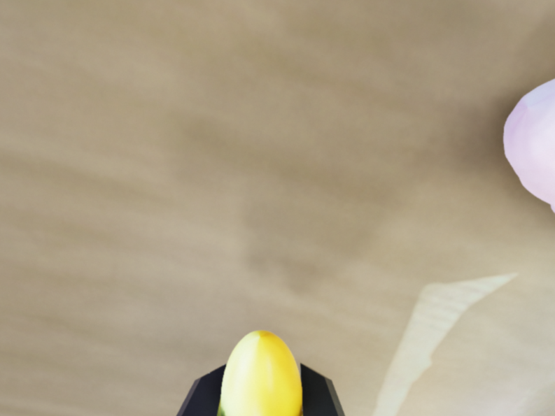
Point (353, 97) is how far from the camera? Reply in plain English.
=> Point (353, 97) appears at a camera distance of 4.6 inches.
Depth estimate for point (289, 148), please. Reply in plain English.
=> In this image, the depth of point (289, 148) is roughly 4.8 inches.
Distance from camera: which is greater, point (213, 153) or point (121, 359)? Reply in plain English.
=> Of point (213, 153) and point (121, 359), the one sitting further away is point (121, 359).
